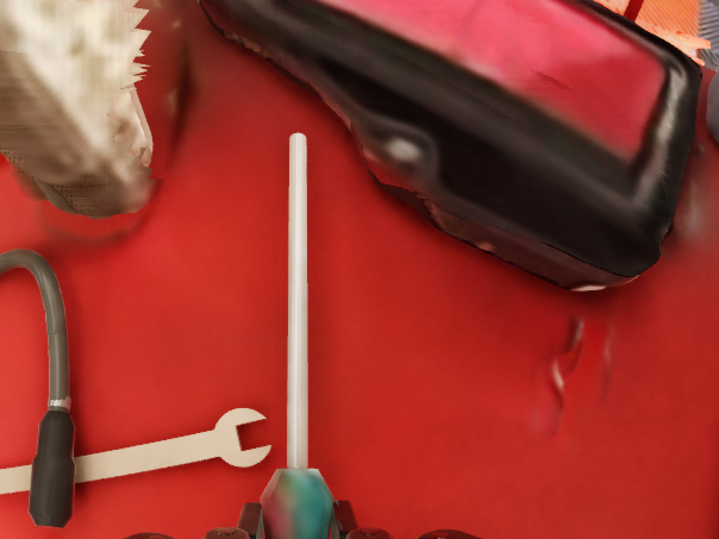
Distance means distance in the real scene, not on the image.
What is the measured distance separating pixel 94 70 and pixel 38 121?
0.090 feet

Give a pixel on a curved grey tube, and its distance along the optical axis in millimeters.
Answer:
(47, 471), 199 millimeters

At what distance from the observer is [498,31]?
23.7 centimetres

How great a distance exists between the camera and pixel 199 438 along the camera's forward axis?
224 mm

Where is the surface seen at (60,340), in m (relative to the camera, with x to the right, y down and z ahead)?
(-0.125, 0.031, 0.222)

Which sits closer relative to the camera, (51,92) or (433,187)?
(51,92)

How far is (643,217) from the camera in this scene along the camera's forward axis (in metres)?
0.227

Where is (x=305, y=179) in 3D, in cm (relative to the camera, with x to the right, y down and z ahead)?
(-2.1, -3.6, 23.0)

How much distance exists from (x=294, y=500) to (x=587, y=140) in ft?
0.576

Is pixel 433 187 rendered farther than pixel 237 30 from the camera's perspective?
No

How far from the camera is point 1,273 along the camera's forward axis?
24.7 cm

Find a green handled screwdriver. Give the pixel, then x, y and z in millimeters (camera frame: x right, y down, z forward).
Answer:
[306, 509], at (-16, 76, 175)

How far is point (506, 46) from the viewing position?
0.236 meters

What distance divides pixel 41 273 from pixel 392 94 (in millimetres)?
170

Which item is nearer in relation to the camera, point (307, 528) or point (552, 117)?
point (307, 528)

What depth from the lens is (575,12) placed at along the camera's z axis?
0.798 ft

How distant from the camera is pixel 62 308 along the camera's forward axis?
226mm

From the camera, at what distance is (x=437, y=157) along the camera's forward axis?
0.230m

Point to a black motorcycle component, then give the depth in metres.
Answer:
[564, 156], 0.228 metres

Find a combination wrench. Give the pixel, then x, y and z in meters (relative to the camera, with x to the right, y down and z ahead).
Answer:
[104,463], at (-0.105, 0.082, 0.219)

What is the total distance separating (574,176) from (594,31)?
0.242 feet
